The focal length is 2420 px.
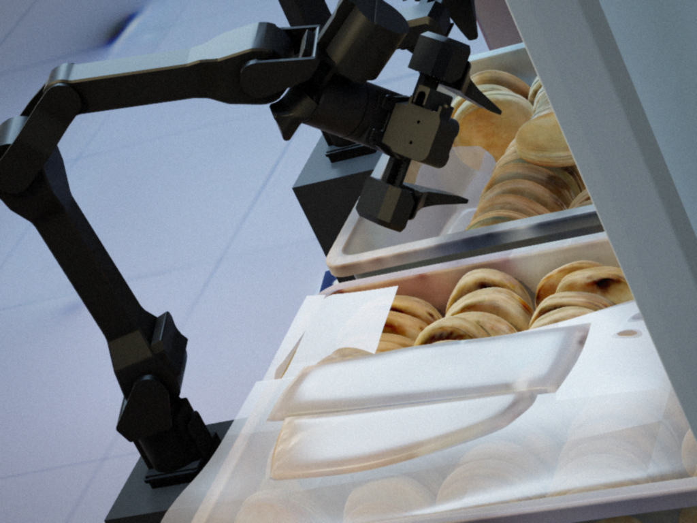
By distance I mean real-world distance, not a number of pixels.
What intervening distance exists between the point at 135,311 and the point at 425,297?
0.926ft

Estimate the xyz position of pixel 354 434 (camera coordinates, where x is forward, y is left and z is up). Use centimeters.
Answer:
(211.5, -0.5, -15.1)

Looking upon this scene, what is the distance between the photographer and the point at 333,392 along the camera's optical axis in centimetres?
219.2

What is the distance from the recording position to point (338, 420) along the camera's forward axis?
84.41 inches

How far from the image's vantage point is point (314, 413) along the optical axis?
2.180 metres

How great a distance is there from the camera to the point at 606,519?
75.80 inches

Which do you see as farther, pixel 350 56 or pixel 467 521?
pixel 350 56

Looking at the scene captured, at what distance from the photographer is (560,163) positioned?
2.428 metres

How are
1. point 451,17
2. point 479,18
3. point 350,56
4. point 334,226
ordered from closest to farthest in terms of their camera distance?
point 350,56 < point 451,17 < point 334,226 < point 479,18

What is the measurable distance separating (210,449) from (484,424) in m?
0.459

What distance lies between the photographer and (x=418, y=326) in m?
2.324

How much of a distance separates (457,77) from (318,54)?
149mm

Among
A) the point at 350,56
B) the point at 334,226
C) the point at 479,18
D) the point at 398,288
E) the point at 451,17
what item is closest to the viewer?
the point at 350,56

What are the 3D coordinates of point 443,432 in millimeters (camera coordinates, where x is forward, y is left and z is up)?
(2064, -81, -146)

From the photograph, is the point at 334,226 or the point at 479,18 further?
the point at 479,18

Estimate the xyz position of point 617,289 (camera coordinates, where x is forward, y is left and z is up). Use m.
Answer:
(2.209, -0.246, -0.026)

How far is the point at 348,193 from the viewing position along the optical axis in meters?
2.884

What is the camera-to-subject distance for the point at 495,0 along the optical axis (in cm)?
338.7

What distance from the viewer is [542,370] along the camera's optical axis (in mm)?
2084

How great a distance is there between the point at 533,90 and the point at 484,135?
7.3 centimetres

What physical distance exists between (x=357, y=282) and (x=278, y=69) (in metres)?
0.286

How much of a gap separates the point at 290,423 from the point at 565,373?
0.262 meters
